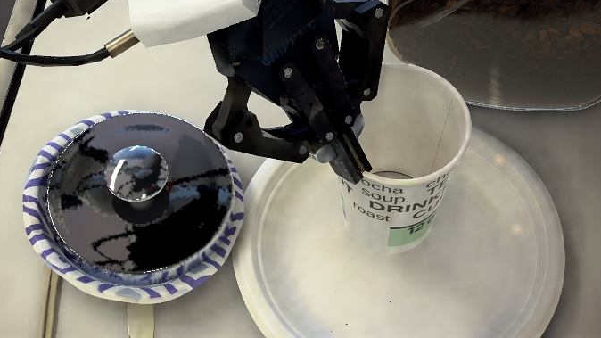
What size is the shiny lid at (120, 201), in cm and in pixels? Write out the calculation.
Actual size ≈ 12.8 cm
Opposite edges: (46, 212), (233, 185)
Size in pixels = √((233 − 46)² + (212 − 185)²) = 189 px
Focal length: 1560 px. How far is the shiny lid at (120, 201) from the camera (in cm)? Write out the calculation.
Distance = focal length × actual size ÷ size in pixels = 1560 × 12.8 ÷ 189 = 105.7 cm
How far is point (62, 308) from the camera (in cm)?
106.9
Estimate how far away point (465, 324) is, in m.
1.05
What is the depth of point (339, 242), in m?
1.09
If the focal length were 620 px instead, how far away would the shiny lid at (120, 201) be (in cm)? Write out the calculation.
Distance = focal length × actual size ÷ size in pixels = 620 × 12.8 ÷ 189 = 42.0 cm
